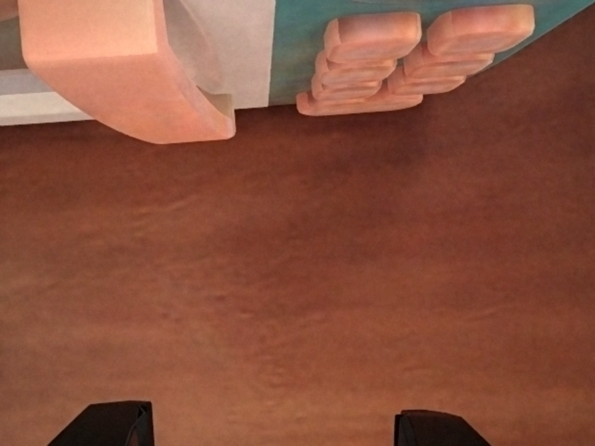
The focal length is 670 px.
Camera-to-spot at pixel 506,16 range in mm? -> 120 mm.
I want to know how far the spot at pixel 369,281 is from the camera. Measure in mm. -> 219 mm.
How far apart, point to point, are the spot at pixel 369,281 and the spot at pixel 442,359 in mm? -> 35 mm.
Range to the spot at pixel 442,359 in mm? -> 221 mm.
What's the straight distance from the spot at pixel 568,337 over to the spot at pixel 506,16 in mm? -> 138 mm.
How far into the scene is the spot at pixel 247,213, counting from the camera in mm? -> 217 mm.
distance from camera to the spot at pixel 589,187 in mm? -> 223 mm.
